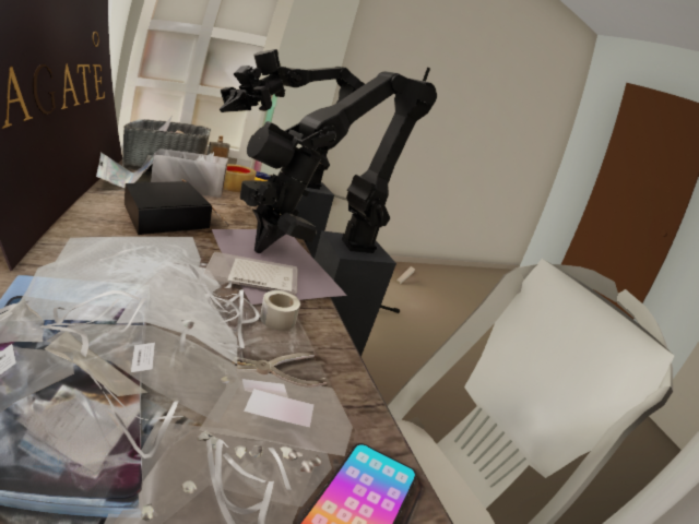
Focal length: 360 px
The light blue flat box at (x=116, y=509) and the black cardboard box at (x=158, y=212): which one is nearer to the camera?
light blue flat box
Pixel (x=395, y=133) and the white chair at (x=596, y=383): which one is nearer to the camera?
white chair at (x=596, y=383)
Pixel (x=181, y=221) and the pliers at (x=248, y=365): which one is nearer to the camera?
pliers at (x=248, y=365)
